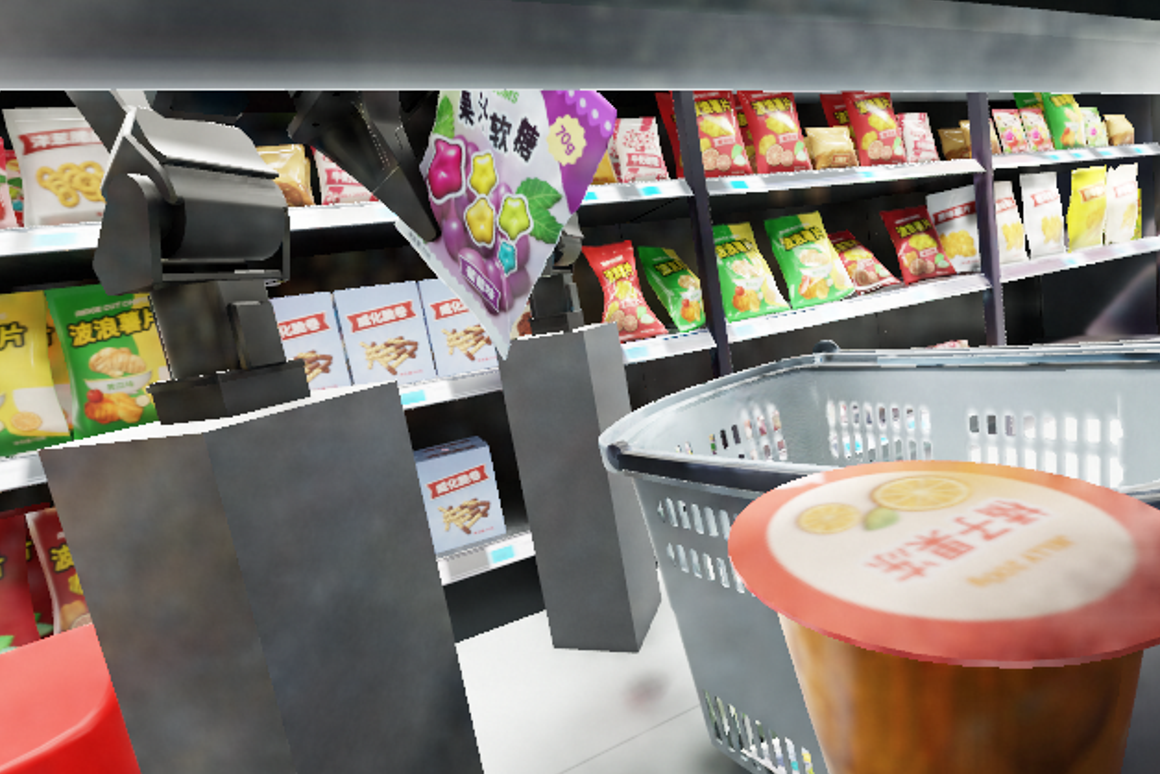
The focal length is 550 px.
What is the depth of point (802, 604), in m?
0.105
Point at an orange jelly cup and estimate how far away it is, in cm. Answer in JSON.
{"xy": [981, 579], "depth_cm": 10.3}
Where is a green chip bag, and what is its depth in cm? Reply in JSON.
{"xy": [808, 266], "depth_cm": 118.1}
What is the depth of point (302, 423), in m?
0.331
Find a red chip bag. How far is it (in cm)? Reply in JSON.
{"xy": [922, 259], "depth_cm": 141.3}
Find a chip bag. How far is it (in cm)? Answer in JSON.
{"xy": [1107, 213], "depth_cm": 155.6}
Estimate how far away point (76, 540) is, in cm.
32.7
